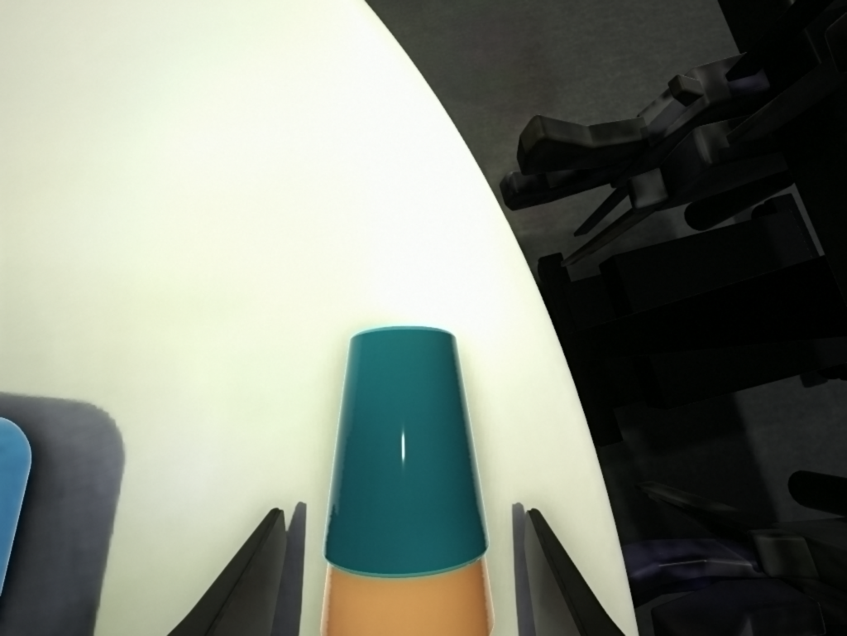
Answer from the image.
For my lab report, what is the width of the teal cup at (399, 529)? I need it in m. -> Around 0.034 m
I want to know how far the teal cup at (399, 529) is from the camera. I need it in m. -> Around 0.075 m
